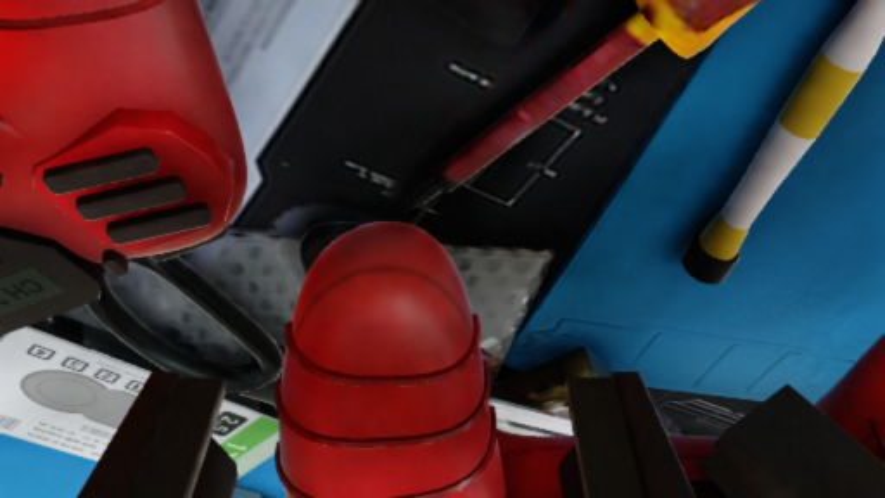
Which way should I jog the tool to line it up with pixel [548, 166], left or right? Right for pixel [548, 166].
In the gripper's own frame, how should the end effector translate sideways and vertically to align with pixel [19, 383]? The gripper should go 12.4cm to the left and 7.4cm down.
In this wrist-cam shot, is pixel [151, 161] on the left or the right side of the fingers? Pretty sure it's left.
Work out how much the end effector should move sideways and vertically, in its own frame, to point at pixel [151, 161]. It's 4.8cm to the left and 3.1cm up.
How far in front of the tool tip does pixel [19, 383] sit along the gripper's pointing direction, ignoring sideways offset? 10.2cm.
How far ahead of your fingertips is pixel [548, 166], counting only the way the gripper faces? Looks like 11.2cm.
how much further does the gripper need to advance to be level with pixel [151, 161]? 3.5cm.
